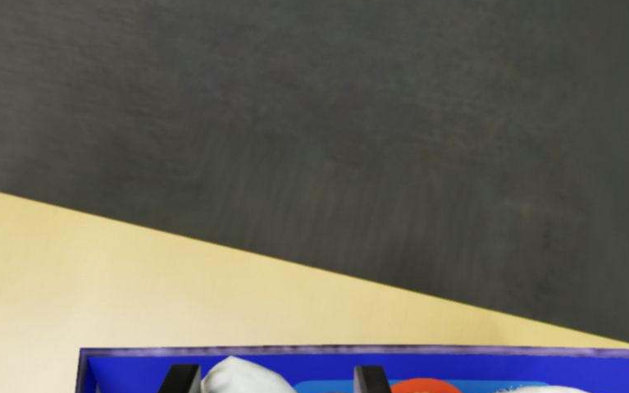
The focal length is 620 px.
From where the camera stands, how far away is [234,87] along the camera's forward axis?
54.70 inches

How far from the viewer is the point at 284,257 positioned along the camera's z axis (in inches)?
49.09

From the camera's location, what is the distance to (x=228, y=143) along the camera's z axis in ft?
4.39

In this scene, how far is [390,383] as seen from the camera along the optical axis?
24.3 cm

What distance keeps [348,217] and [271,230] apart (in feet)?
0.53

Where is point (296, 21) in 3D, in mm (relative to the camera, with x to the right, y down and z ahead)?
(-43, -411, 1458)

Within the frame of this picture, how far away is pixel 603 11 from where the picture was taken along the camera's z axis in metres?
1.48

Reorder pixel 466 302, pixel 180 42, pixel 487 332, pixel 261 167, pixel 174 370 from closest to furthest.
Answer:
pixel 174 370
pixel 487 332
pixel 466 302
pixel 261 167
pixel 180 42

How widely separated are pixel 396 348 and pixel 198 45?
129.6cm

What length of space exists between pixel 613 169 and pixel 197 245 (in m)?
1.12

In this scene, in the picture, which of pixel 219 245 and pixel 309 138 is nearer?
pixel 219 245

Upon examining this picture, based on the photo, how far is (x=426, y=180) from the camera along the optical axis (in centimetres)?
131.5

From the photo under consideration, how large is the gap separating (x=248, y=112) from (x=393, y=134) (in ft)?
1.05

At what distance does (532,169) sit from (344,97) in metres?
0.43

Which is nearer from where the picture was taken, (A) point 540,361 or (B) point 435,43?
(A) point 540,361

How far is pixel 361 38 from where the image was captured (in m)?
1.44

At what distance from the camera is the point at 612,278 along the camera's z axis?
4.086 ft

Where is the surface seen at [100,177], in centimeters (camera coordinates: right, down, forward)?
(-45.5, -4.0, 130.2)

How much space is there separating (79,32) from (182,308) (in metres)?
1.16

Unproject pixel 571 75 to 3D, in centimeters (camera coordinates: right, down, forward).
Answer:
(57.9, -27.2, 141.7)

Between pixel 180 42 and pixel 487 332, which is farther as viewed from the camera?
pixel 180 42

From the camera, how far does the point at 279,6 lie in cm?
147.2

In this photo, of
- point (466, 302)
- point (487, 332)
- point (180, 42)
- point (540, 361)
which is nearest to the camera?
point (540, 361)
